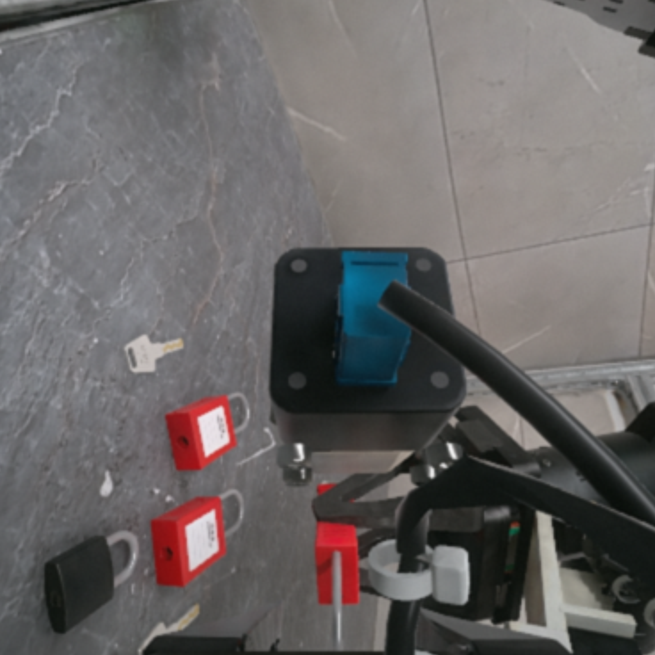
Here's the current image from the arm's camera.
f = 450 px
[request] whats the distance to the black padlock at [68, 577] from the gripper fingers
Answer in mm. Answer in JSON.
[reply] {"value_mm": 127}
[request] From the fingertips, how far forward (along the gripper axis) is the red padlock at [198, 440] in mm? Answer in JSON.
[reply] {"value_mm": 121}
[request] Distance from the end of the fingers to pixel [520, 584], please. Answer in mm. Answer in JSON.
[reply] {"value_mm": 116}
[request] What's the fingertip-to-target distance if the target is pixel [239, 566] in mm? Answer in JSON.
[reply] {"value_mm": 206}
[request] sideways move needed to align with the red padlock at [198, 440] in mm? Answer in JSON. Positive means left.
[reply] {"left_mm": 85}
